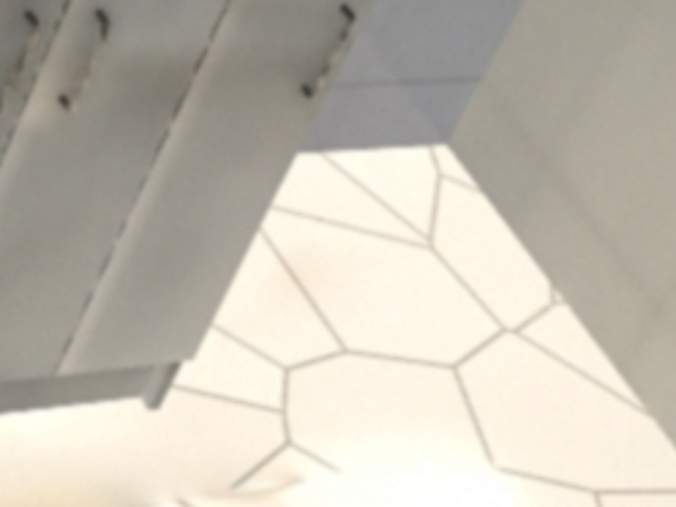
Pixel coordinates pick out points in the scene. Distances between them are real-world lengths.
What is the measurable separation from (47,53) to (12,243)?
1.029 ft

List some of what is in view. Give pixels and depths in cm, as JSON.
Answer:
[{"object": "base cupboard door", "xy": [31, 303], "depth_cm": 360.0}]

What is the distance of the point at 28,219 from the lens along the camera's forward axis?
11.406 ft

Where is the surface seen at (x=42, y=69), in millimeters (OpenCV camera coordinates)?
(-340, -212, 3293)

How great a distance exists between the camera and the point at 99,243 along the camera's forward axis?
11.753 ft

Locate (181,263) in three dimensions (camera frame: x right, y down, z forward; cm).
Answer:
(-20.3, 1.2, 369.8)

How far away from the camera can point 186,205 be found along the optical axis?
11.865ft

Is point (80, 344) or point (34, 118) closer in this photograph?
point (34, 118)

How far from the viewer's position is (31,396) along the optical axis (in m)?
3.821

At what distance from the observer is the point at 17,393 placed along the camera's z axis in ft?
12.472

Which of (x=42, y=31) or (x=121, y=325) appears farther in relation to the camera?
(x=121, y=325)

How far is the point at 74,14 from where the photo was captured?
325.4 cm

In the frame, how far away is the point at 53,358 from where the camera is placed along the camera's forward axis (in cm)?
370.7

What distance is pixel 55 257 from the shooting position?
3.558 metres

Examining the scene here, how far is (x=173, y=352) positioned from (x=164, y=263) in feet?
0.643

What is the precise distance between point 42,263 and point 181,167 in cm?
20.9

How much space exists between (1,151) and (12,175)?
0.051 m
